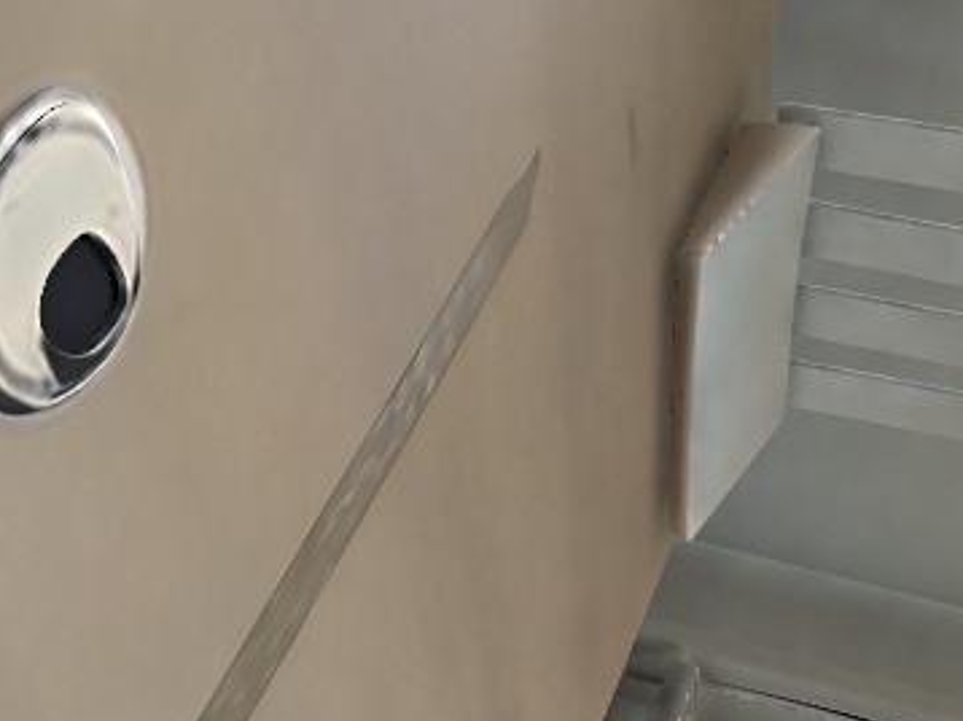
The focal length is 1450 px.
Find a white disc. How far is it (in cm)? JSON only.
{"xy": [33, 184], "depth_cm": 24.8}
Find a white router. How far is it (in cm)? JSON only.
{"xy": [730, 372], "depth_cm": 83.7}
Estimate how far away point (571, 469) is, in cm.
65.6
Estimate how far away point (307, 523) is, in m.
0.398
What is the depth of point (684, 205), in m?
0.741
